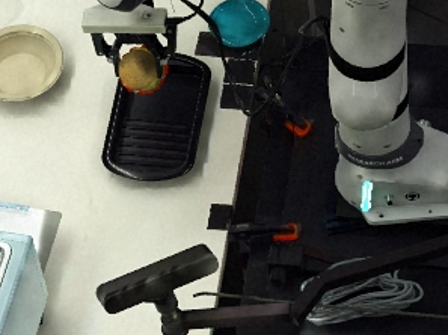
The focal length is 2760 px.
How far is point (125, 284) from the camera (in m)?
3.85
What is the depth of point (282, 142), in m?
4.57
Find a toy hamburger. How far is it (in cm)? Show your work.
Position in the image: (135, 77)
Edges: (122, 57), (159, 87)
Span in the image = sqrt((159 - 122)**2 + (87 - 57)**2) = 48 px
Physical span ~ 8.2 cm
Depth = focal length * physical span / span in the image = 2760 * 8.2 / 48 = 471.5 cm
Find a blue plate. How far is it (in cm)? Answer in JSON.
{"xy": [237, 26], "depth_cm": 466.6}
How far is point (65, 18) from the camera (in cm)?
473.1
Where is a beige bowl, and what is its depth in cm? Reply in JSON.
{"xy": [12, 55], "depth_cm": 469.9}
